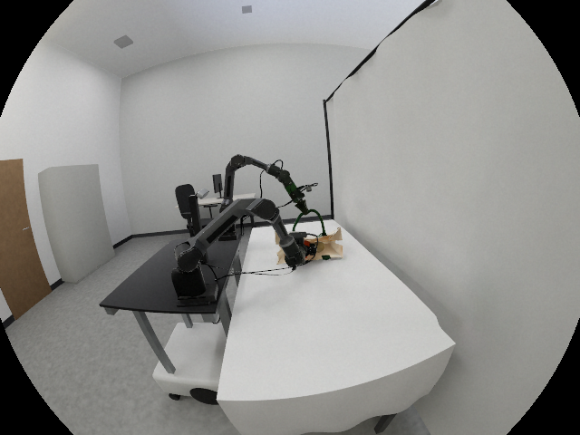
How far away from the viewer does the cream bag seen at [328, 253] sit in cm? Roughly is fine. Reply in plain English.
About 103 cm.

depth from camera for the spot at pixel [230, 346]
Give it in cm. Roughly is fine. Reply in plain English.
I'd estimate 49 cm.

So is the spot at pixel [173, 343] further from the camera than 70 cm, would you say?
Yes

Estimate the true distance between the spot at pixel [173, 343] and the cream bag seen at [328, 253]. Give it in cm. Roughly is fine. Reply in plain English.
About 110 cm.

